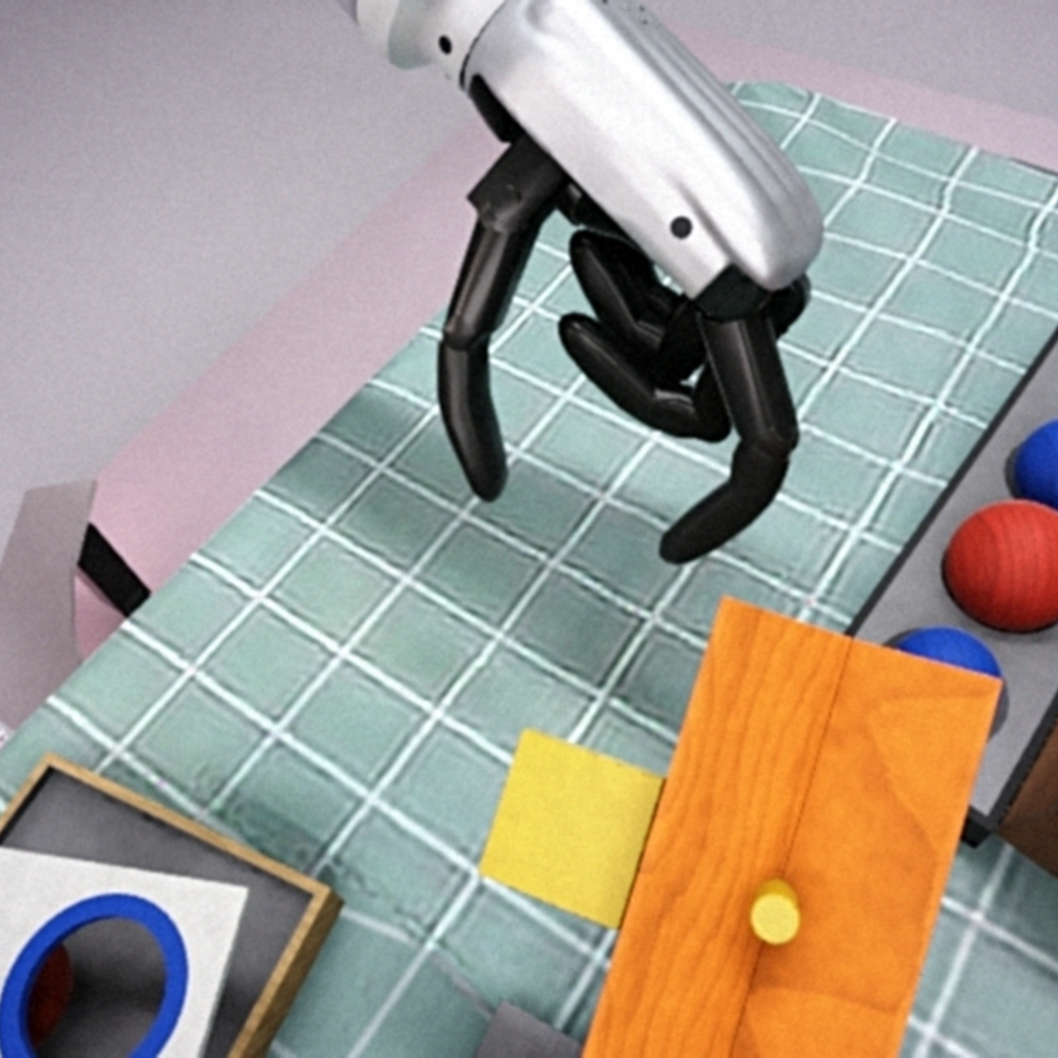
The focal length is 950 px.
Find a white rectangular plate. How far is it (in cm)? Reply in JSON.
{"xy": [3, 889], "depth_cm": 26.8}
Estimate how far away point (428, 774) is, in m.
0.345
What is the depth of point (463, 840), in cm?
33.1
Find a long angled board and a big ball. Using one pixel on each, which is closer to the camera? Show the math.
Long angled board: pixel (752, 878), depth: about 19.2 cm
Big ball: pixel (1032, 583), depth: about 31.8 cm
Comparison: 19.2 < 31.8
Answer: long angled board
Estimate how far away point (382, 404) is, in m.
0.445
